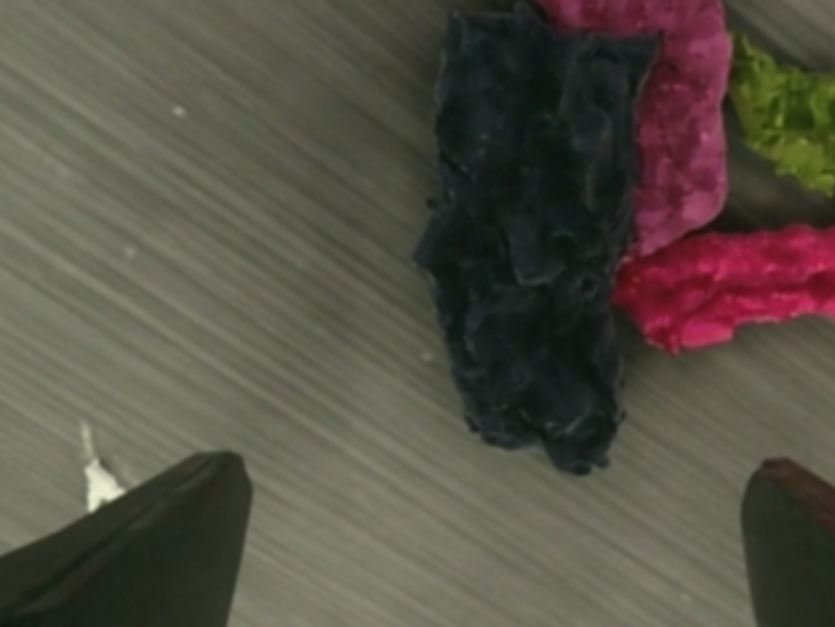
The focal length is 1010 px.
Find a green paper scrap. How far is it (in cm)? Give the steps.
Position in the image: (829, 143)
Endpoints: (778, 175), (807, 73)
Size in pixels = √((807 − 778)² + (175 − 73)²) = 106 px
Actual size ≈ 1.9 cm
Distance from the camera = focal length × actual size / size in pixels = 1010 × 1.9 / 106 = 18.1 cm
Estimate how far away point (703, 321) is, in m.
0.198
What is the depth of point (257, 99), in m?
0.198
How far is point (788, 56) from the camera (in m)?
0.195
